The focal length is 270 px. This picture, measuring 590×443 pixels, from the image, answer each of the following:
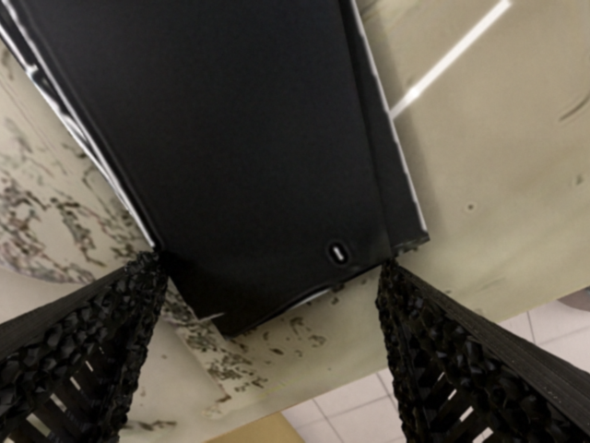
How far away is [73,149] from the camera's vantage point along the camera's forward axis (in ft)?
0.29

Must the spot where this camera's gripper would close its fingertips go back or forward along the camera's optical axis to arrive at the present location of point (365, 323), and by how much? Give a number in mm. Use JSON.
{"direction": "forward", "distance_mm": 21}

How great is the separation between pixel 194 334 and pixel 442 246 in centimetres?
11.0

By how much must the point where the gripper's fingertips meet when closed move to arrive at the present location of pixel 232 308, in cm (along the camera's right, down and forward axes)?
(-1.5, 1.6, 0.2)

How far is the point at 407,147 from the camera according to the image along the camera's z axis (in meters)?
0.10

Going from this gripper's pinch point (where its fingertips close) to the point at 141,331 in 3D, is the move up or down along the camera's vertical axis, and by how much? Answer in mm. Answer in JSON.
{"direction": "down", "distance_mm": 17}

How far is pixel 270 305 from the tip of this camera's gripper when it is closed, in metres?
0.01

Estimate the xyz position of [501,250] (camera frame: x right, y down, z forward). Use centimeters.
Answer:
(8.1, 1.2, 11.3)

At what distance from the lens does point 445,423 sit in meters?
0.07

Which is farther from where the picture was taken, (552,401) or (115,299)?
(115,299)

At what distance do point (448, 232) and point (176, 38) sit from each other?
11.0 centimetres

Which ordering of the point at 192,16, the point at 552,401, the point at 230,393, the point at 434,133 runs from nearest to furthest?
1. the point at 552,401
2. the point at 192,16
3. the point at 434,133
4. the point at 230,393

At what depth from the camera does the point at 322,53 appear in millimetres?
72

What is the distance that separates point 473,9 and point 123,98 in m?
0.10

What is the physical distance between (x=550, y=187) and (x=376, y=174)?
2.71 inches

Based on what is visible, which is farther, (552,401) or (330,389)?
(330,389)

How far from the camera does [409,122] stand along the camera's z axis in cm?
9.2

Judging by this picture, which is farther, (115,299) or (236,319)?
(236,319)

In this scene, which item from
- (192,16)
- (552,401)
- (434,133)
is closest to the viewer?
(552,401)

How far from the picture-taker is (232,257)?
0.09 meters

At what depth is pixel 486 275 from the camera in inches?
4.60

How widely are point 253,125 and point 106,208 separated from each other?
64 mm

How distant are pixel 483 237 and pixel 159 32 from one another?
127mm

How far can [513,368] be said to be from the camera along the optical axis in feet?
0.16

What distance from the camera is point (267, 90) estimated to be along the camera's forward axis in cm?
7.5

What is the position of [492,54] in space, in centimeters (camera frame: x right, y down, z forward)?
(6.0, -5.0, 8.7)

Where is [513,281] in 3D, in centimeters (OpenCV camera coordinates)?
(9.0, 2.5, 11.9)
